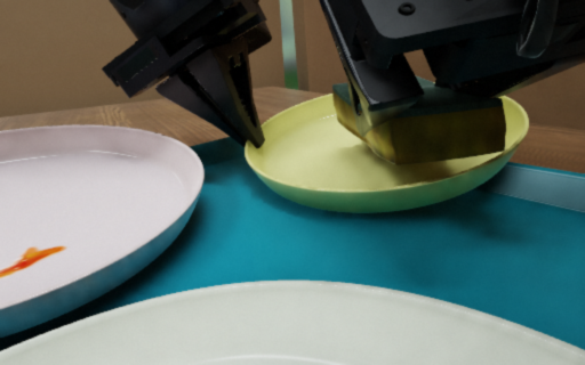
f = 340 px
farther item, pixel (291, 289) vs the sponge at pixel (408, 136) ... The sponge at pixel (408, 136).
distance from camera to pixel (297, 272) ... 5.7 inches.
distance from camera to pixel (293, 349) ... 3.8 inches.
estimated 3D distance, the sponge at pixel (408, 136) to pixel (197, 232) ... 4.6 inches.
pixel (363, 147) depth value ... 10.0 inches.
